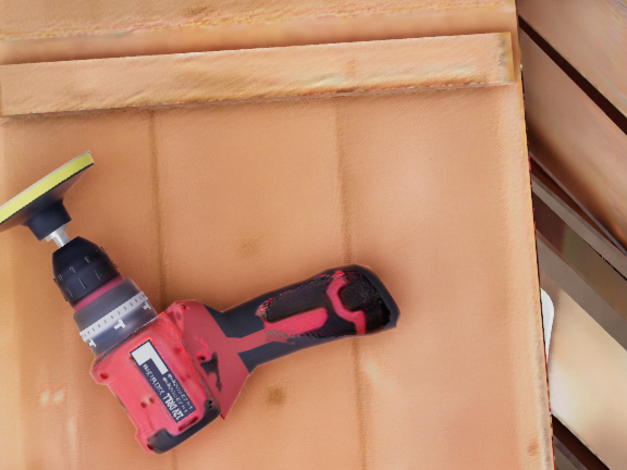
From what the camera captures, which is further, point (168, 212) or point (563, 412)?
point (563, 412)

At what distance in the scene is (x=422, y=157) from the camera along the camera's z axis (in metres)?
2.194

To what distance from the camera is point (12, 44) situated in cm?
219.4

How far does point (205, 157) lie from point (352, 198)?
0.102 metres

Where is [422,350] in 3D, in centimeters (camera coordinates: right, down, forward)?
(7.3, 7.7, 217.5)

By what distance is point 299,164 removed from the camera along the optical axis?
86.21 inches

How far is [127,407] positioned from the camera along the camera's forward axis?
2.119 metres

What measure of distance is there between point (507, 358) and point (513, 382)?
0.054 feet

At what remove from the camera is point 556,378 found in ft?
7.647

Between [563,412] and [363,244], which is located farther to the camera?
[563,412]

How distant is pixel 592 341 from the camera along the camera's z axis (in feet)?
7.663

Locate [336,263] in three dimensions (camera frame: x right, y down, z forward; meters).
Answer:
(0.016, 0.019, 2.181)

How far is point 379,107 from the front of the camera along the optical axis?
7.210ft

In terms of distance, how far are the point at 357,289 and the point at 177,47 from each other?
21.3 centimetres

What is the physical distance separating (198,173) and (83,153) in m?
0.103

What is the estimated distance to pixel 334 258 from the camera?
7.157 ft
